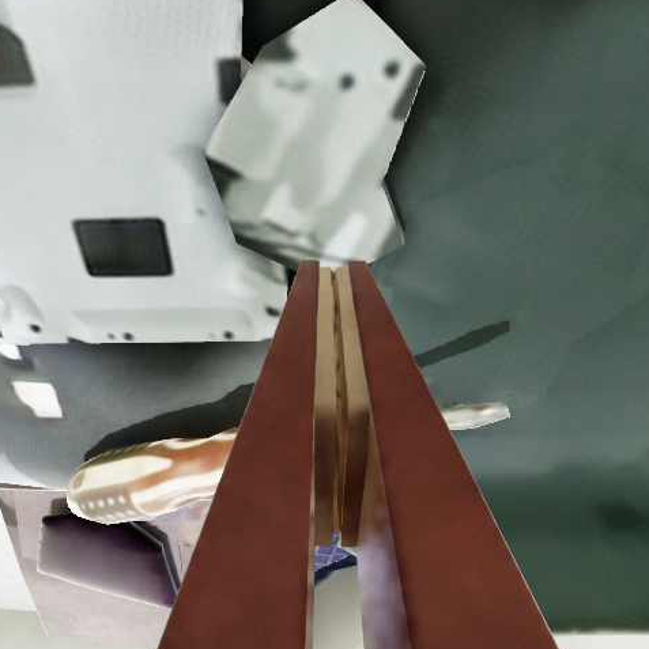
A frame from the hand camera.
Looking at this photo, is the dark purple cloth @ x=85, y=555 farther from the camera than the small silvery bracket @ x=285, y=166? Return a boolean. True
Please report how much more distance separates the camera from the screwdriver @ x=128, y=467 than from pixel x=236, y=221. 48 mm.
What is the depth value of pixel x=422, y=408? 31 mm.
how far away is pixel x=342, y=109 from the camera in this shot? 97 mm.
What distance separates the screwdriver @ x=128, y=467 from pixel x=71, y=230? 102 mm.
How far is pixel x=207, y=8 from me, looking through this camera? 90 mm.
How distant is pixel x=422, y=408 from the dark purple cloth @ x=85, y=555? 591 mm.
